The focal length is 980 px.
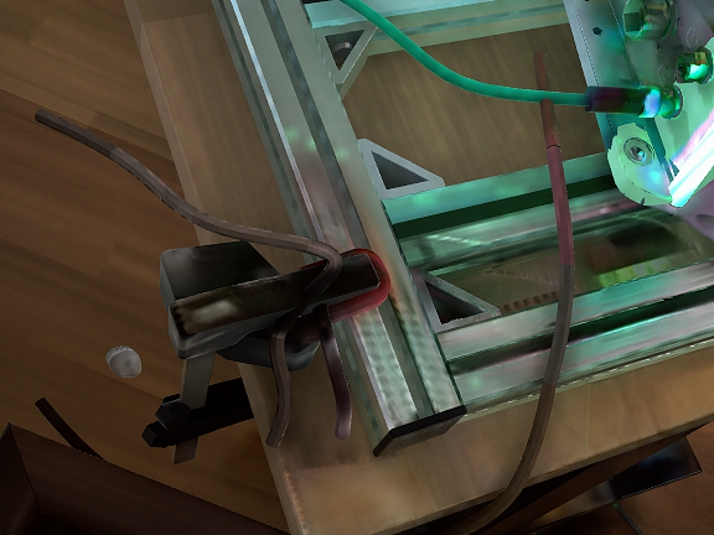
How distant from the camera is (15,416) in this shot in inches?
46.16

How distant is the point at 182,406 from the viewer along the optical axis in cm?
51.4

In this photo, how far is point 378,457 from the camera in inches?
18.60

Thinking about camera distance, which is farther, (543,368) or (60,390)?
(60,390)

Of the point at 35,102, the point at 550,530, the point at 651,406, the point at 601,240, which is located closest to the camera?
the point at 651,406

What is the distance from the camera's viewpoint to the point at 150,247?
130.0 cm

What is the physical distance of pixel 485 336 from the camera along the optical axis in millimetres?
469

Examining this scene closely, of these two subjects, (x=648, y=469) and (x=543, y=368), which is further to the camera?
(x=648, y=469)

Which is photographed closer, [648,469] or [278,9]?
[278,9]

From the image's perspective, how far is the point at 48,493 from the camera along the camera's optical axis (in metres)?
0.49

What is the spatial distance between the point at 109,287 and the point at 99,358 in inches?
3.79

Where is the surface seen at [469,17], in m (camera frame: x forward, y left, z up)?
(0.573, -0.065, 0.146)

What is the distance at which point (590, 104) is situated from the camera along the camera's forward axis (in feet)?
1.57

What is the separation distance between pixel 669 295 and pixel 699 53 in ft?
0.40

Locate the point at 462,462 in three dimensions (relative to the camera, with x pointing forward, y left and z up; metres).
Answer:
(0.480, -0.052, -0.095)

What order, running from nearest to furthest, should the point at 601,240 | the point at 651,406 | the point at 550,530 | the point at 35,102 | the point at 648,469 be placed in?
the point at 651,406, the point at 601,240, the point at 648,469, the point at 550,530, the point at 35,102

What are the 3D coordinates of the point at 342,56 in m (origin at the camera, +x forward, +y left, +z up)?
(0.547, 0.008, 0.117)

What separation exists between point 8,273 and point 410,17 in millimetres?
852

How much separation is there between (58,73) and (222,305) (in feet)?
3.53

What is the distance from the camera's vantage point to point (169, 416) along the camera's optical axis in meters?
0.51

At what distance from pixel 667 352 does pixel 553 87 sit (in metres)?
0.18

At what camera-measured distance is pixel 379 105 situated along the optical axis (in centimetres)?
56.2

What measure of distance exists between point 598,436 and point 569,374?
0.164 ft
